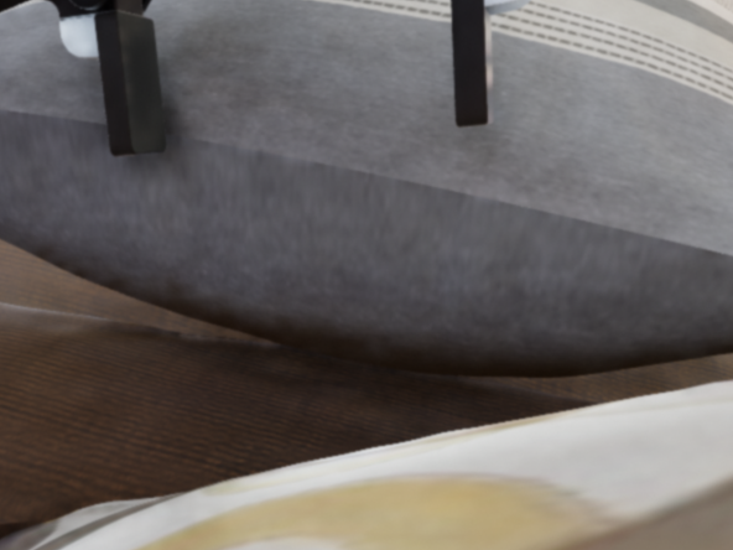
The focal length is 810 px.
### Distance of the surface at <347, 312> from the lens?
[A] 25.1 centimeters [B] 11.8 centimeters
[A] 25.1 centimeters

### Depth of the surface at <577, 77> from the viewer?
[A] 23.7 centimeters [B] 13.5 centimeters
[A] 23.7 centimeters

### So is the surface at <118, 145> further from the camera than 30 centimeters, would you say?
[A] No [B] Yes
[A] No

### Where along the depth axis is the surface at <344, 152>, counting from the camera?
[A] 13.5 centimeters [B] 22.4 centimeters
[B] 22.4 centimeters

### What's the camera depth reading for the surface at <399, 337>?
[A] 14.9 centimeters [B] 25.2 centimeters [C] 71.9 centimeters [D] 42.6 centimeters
[B] 25.2 centimeters

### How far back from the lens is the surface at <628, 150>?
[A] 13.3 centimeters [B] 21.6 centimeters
[B] 21.6 centimeters

